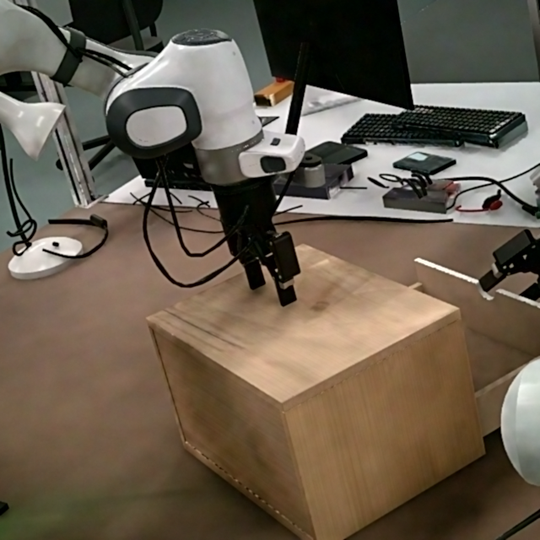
Identify whichever of the white desk lamp near (24, 266) and pixel (464, 416) lies farther from the camera. Answer in a sentence.
That's the white desk lamp near (24, 266).

Distance of the dark flat box near (434, 165) from the lens? Round it. Answer in a sentence.
Its depth is about 8ft.

Can you tell how far pixel (237, 235) is from the camera? Round it. Answer in a sentence.
It's about 5ft away.

In this image, which is closer: the keyboard near (378, 126) or pixel (450, 480)? Answer in a sentence.
Pixel (450, 480) is nearer the lens.

How far is the keyboard near (378, 126) to the white desk lamp near (24, 266)? Round it. Answer in a sentence.
That's roughly 3ft.

From this vantage point, how far off is pixel (492, 526)? Round it. Answer in a sentence.
I'd estimate 5ft.

What distance is there between the dark flat box near (434, 165) and pixel (492, 526)? Round it. Tell me briefly.
Roughly 4ft in a straight line.

